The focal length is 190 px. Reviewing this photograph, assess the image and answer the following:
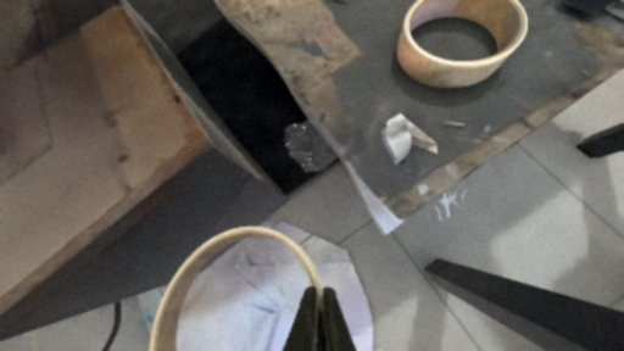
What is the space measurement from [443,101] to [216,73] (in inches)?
31.57

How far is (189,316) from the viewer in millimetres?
547

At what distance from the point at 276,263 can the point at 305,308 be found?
1.663 ft

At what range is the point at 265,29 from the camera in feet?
0.767

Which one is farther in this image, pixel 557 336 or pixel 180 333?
pixel 180 333

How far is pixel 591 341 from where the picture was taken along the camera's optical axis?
5.99 inches

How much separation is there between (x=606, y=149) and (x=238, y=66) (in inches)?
41.59

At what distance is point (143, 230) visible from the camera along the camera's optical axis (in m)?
0.236

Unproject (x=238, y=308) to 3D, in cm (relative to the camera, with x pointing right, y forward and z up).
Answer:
(-19.8, 51.3, -35.8)

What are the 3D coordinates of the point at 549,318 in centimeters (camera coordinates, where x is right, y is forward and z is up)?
(23.2, 18.7, -14.0)

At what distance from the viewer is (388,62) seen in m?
0.190

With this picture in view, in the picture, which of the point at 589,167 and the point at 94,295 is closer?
the point at 94,295

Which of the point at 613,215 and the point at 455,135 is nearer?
the point at 455,135

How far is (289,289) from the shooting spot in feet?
1.675

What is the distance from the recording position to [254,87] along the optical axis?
68.3 centimetres

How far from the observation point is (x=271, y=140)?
0.623 m

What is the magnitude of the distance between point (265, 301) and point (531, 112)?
2.001ft
